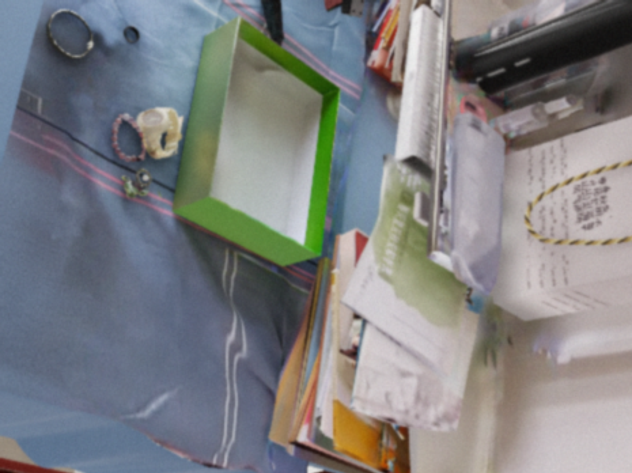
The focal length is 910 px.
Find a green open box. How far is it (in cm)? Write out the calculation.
Location: (262, 152)
Endpoints: (243, 247), (281, 46)
Size in the image = √((281 - 243)² + (247 - 46)²) = 205 px
Physical size ≈ 29.4 cm
Depth = focal length × physical size / size in the image = 910 × 29.4 / 205 = 130.5 cm
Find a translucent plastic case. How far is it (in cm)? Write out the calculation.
Location: (476, 166)
Endpoints: (473, 289), (479, 118)
Size in the image = √((479 - 473)² + (289 - 118)²) = 171 px
Physical size ≈ 23.7 cm
Depth = focal length × physical size / size in the image = 910 × 23.7 / 171 = 126.1 cm
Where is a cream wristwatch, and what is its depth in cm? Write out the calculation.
Location: (148, 118)
Endpoints: (156, 108), (172, 156)
Size in the image = √((172 - 156)² + (156 - 108)²) = 51 px
Physical size ≈ 6.3 cm
Depth = focal length × physical size / size in the image = 910 × 6.3 / 51 = 112.4 cm
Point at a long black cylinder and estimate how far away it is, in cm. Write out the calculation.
Location: (537, 59)
Endpoints: (565, 12), (583, 60)
Size in the image = √((583 - 565)² + (60 - 12)²) = 51 px
Physical size ≈ 7.1 cm
Depth = focal length × physical size / size in the image = 910 × 7.1 / 51 = 126.7 cm
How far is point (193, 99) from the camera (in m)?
1.230
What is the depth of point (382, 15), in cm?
155.9
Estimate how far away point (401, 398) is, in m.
1.129
